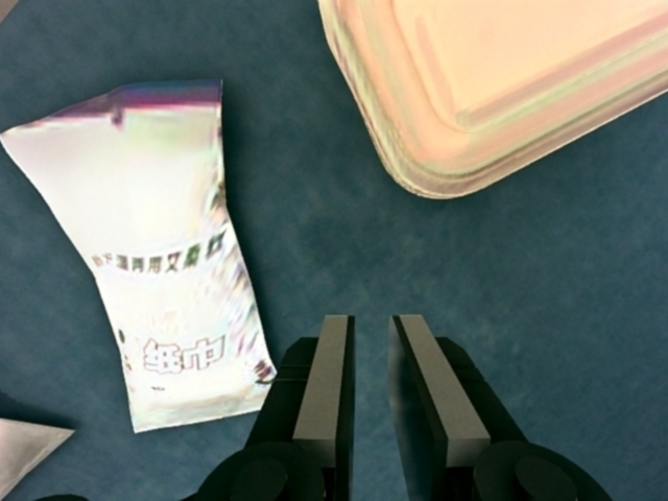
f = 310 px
The small white packet at (165, 218) has a depth from the camera of 18.2 centimetres.
The distance from the camera to point (429, 81) is 13.7 centimetres.
The camera sees point (191, 47) at a depth of 19.2 centimetres.
The small white packet at (165, 218) lies at a distance from point (7, 469) of about 22.6 centimetres.
